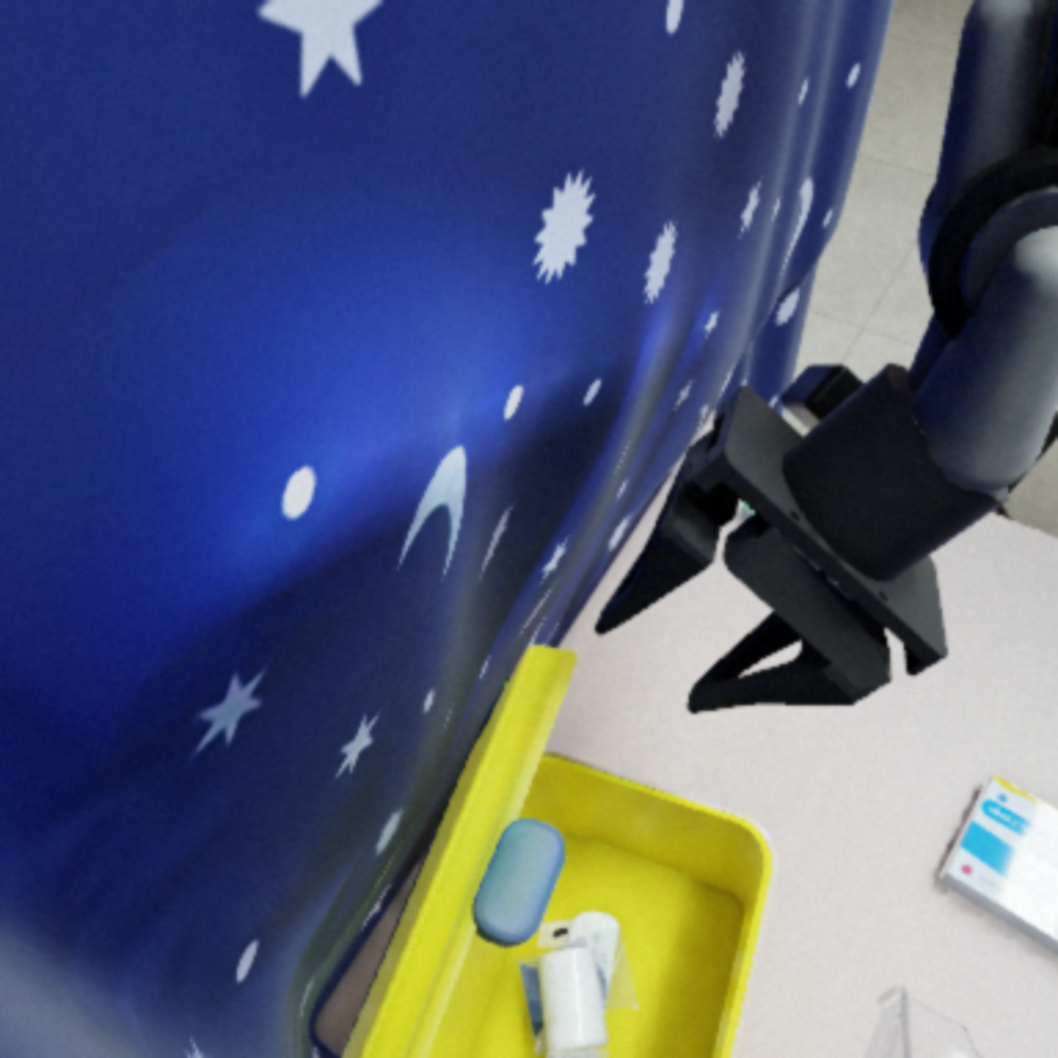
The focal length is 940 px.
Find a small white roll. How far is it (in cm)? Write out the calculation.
Pixel: (579, 1007)
Edge pixels: (540, 992), (600, 986)
Apparent size = √((600 − 540)² + (992 − 986)²) = 60 px
True size ≈ 3.5 cm
Depth = focal length × true size ÷ apparent size = 940 × 3.5 ÷ 60 = 54.8 cm
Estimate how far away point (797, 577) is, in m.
0.303
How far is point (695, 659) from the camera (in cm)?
72.5
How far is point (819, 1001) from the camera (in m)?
0.582
